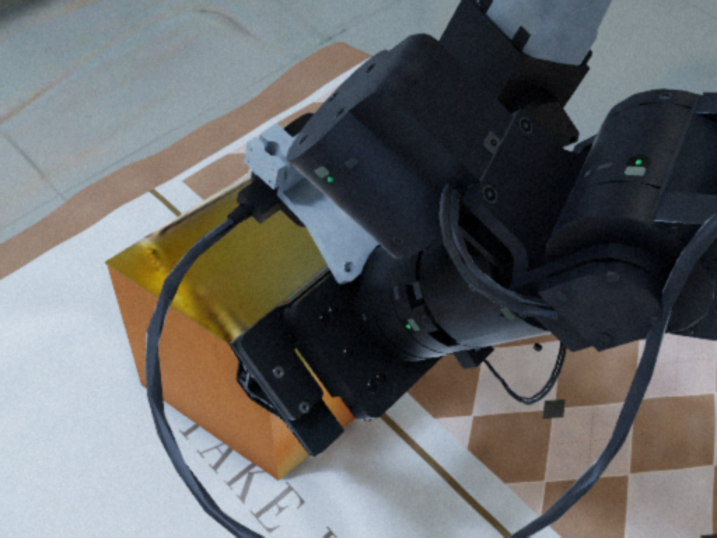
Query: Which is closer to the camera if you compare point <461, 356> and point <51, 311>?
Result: Point <461, 356>.
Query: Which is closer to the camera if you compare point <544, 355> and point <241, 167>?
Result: Point <544, 355>.
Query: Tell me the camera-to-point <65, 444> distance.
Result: 643 millimeters.
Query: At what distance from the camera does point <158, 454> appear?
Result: 639 millimeters.
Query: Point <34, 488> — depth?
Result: 625 millimeters.
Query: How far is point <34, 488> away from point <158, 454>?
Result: 76 millimeters.
